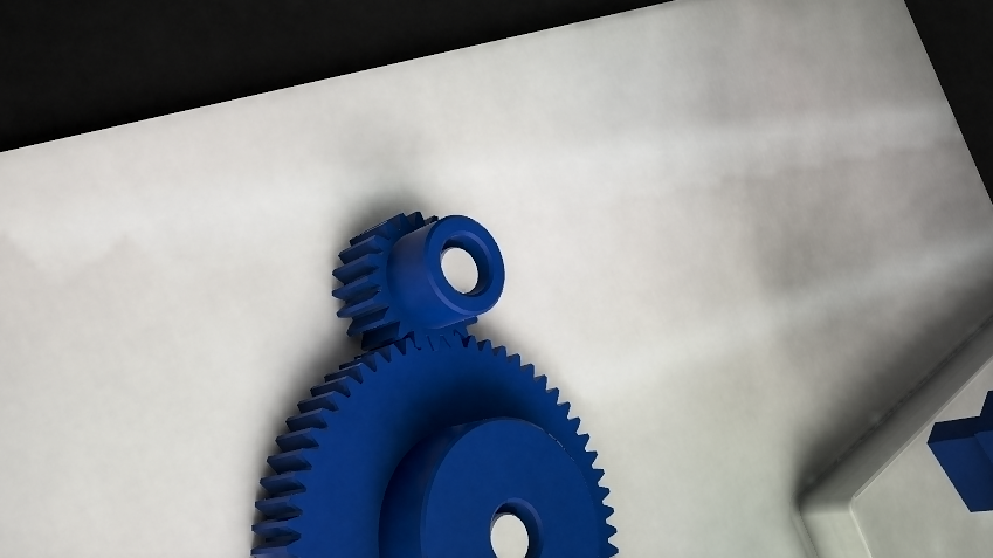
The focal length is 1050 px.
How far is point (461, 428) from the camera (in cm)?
15.1
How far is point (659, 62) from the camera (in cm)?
23.8
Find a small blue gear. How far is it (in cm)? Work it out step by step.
Location: (399, 307)
Edges: (341, 282), (505, 280)
Size in the image = √((505 - 341)² + (282 - 280)²) = 164 px
Real size ≈ 2.6 cm
Distance = focal length · real size / size in the image = 1050 · 2.6 / 164 = 16.6 cm
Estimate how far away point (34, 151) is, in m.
0.143
